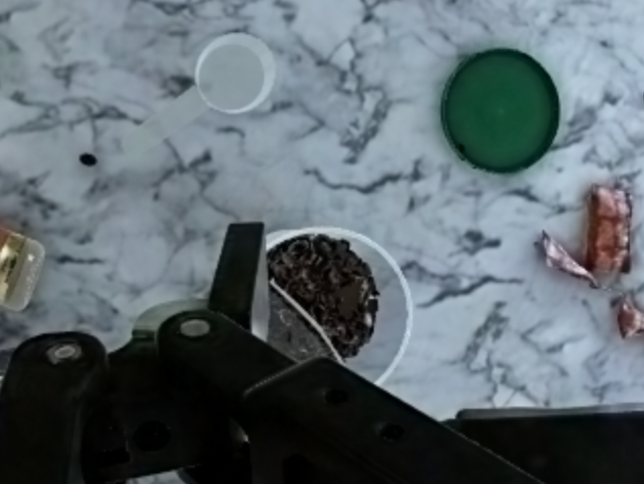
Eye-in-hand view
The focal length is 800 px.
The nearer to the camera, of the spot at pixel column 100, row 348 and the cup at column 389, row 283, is the spot at pixel column 100, row 348.
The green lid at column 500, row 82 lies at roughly 20.8 inches from the camera.
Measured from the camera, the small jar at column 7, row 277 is 17.7 inches away.
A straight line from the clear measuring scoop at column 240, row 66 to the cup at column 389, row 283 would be 6.8 inches long.
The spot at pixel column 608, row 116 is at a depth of 21.6 inches.
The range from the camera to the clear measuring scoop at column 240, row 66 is 19.6 inches.
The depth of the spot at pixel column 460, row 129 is 20.8 inches.
